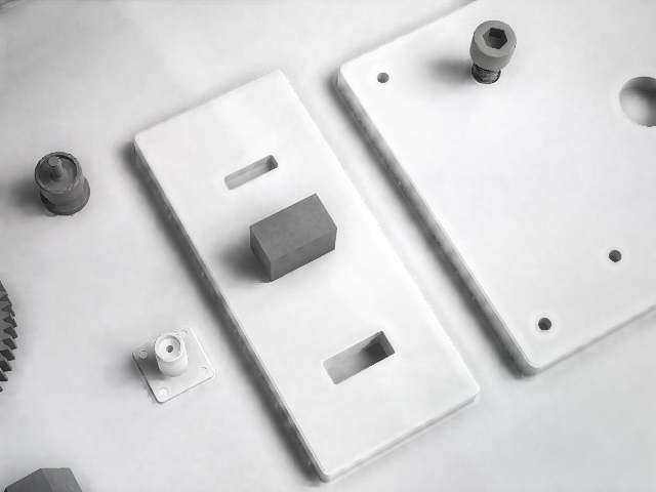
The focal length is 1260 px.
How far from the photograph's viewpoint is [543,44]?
391 mm

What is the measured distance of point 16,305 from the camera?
361mm

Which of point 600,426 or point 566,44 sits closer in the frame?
point 600,426

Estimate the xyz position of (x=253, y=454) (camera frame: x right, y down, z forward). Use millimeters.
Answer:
(-20, 57, 347)

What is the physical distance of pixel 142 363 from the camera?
1.160ft

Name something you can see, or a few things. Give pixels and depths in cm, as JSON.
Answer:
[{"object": "socket head screw", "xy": [491, 55], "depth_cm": 36.7}]

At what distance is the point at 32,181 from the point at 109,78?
41 millimetres

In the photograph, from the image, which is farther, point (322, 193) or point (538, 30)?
point (538, 30)

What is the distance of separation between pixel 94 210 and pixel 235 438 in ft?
0.264

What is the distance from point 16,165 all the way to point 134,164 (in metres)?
0.035

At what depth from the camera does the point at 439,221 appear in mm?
367

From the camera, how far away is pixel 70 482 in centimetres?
32.7

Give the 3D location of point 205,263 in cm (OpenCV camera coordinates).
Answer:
(-3.5, 0.5, 35.9)

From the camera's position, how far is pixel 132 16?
39.9 centimetres

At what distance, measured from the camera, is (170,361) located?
33.9cm

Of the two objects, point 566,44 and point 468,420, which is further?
point 566,44

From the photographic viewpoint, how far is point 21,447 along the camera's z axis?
345mm

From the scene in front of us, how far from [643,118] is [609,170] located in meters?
0.027
